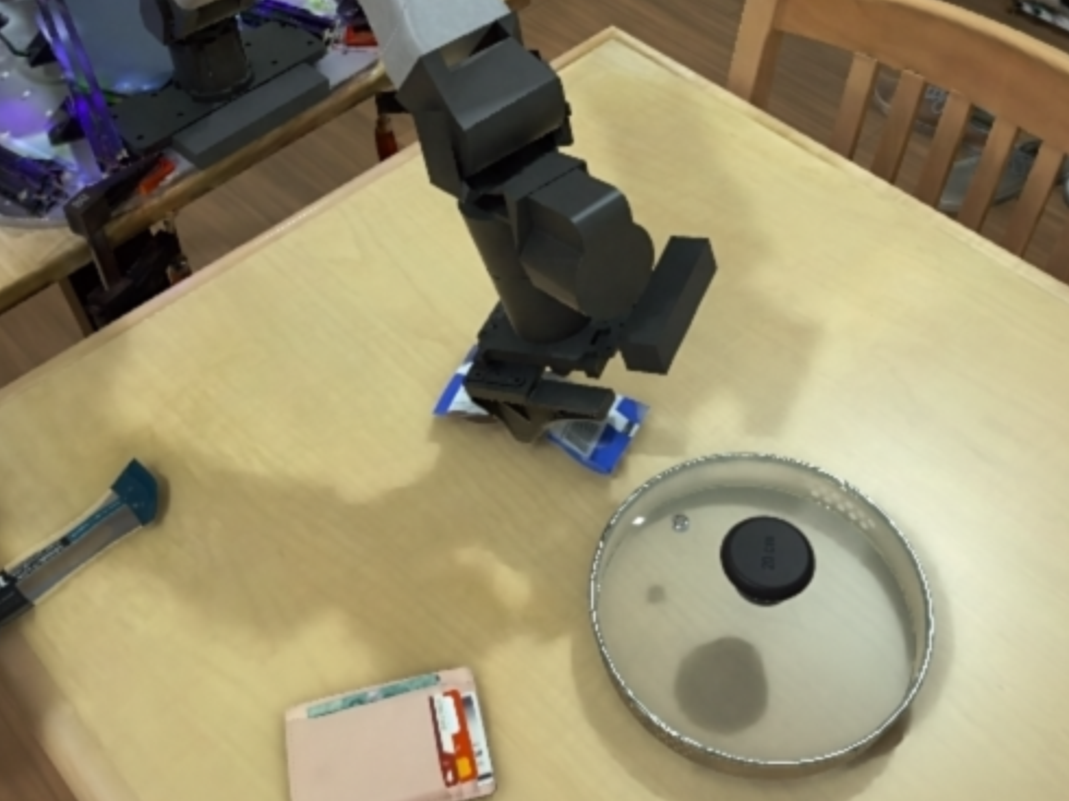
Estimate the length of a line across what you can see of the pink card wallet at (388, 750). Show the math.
Actual span: about 11.3 cm
Edges: (288, 775), (484, 728)
Apparent span = sqrt((484 - 288)^2 + (775 - 728)^2) = 202 px
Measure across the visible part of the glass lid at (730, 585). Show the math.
Actual span: about 20.3 cm
Edges: (636, 491), (881, 736)
Apparent span = sqrt((881 - 636)^2 + (736 - 491)^2) = 346 px
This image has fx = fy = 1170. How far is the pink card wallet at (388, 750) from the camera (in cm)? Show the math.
Depth = focal length * actual span / apparent span = 1170 * 11.3 / 202 = 65.5 cm
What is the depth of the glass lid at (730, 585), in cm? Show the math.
Depth = focal length * actual span / apparent span = 1170 * 20.3 / 346 = 68.6 cm
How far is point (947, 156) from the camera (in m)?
1.038
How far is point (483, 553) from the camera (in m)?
0.764
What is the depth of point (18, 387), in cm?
86.3
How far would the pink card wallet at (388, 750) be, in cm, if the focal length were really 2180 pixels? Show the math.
Depth = focal length * actual span / apparent span = 2180 * 11.3 / 202 = 122.0 cm
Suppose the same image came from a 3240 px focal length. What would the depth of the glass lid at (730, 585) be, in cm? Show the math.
Depth = focal length * actual span / apparent span = 3240 * 20.3 / 346 = 190.1 cm
